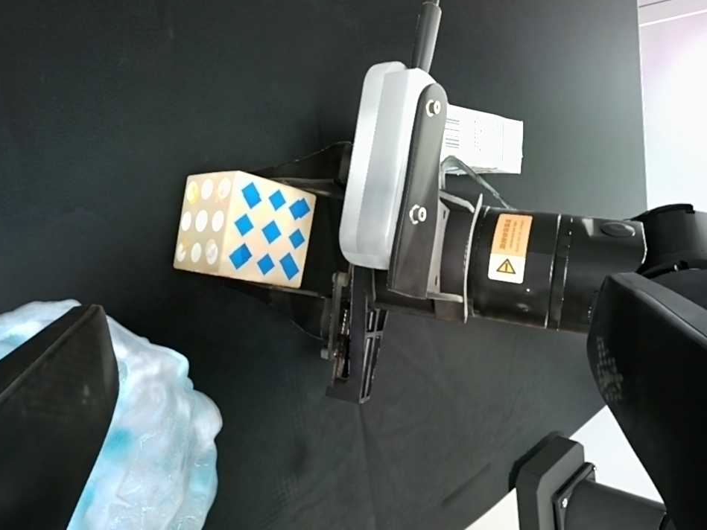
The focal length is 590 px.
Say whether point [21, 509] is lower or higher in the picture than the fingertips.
Point [21, 509] is lower in the picture.
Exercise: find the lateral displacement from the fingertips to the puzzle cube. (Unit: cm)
4.8 cm left or so.
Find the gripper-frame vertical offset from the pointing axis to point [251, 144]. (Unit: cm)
Shift 5.0 cm down.
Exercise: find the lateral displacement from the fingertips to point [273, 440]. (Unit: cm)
4.0 cm left or so.
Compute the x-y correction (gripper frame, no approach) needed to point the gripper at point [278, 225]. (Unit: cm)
You'd move 3.0 cm left and 7.3 cm down.
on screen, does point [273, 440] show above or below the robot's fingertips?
Point [273, 440] appears below the robot's fingertips in the photo.
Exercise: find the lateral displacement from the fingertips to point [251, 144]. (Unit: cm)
5.1 cm left or so.
